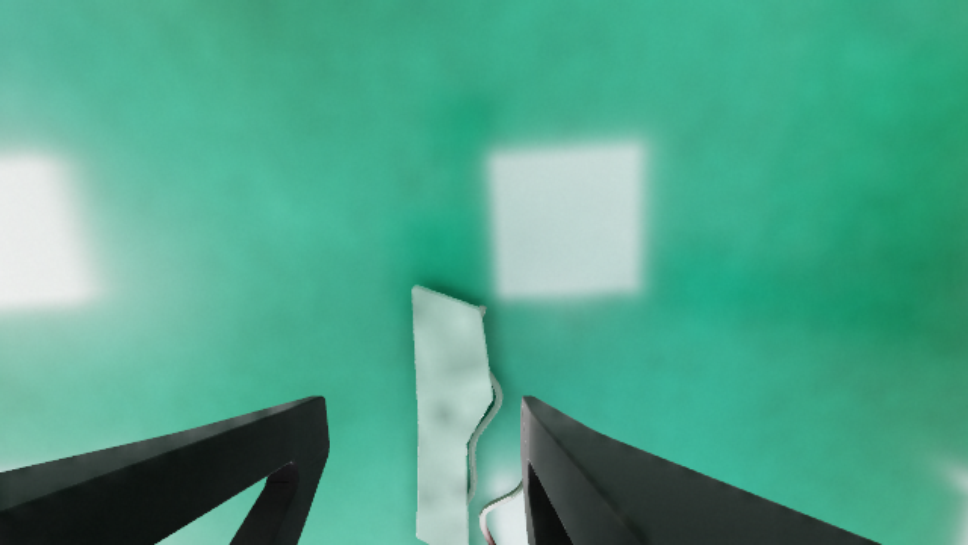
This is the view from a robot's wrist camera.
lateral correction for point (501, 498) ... right
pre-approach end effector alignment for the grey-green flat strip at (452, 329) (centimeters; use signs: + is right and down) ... [0.3, -0.4]
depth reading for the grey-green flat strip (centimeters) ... 13.5
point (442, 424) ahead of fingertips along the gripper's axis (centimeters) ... 4.7
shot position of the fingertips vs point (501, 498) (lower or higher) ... higher
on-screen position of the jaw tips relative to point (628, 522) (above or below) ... above
